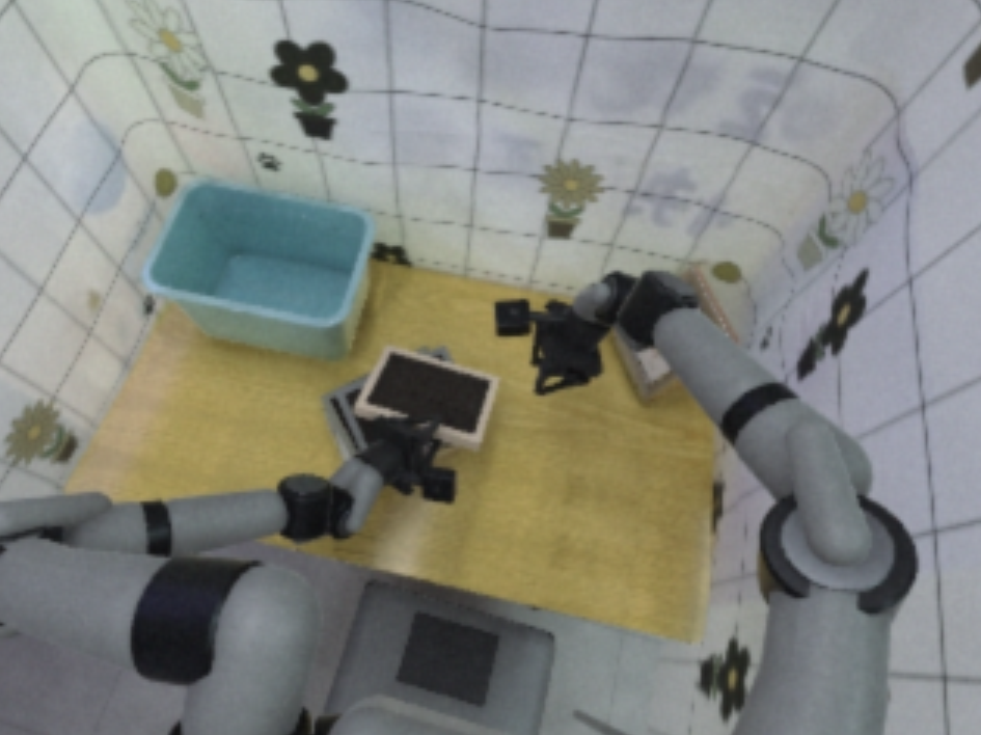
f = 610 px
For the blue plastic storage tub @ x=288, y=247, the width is 32.3 centimeters.
